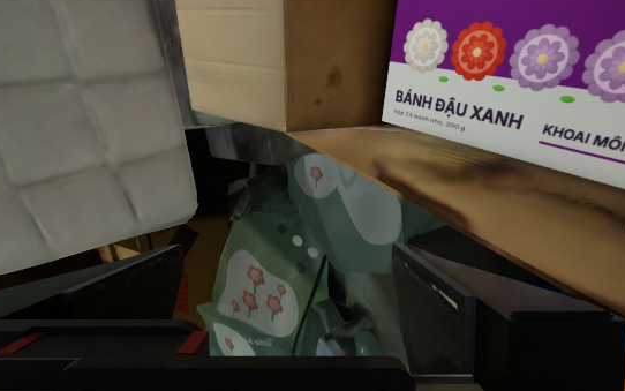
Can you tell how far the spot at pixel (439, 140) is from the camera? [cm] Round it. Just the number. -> 34
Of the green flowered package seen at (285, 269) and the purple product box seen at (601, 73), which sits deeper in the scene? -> green flowered package
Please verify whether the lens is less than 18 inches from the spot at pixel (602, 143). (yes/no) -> Yes
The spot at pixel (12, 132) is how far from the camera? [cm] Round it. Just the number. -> 38
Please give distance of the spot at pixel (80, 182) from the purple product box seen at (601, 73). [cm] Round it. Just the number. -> 52
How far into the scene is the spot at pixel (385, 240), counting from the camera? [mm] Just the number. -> 519
